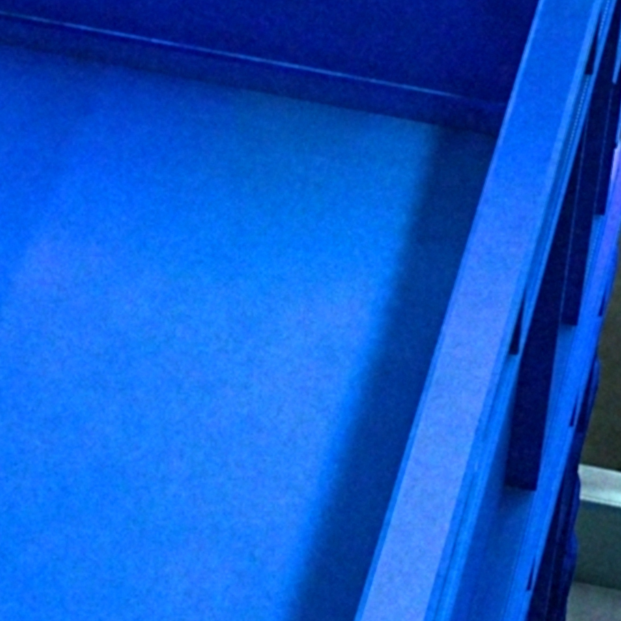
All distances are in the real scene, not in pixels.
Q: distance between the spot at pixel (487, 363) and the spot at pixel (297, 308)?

They're about 0.23 metres apart.

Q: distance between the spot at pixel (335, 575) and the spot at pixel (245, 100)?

They're about 0.15 metres apart.

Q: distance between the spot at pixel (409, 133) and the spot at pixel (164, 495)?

They're about 0.13 metres apart.

